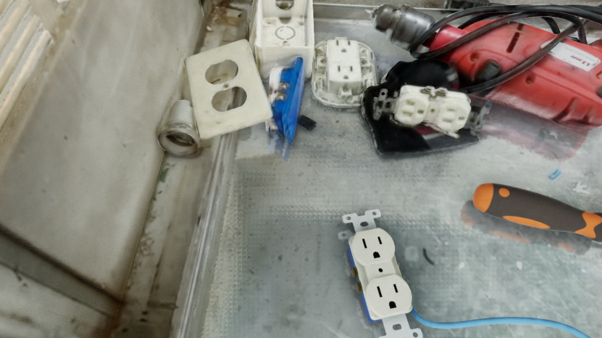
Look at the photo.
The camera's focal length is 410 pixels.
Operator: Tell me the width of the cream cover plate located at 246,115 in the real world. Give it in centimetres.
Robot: 7.1
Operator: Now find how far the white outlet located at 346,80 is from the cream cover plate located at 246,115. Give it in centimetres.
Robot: 11.2
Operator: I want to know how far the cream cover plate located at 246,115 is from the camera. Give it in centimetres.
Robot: 38.9
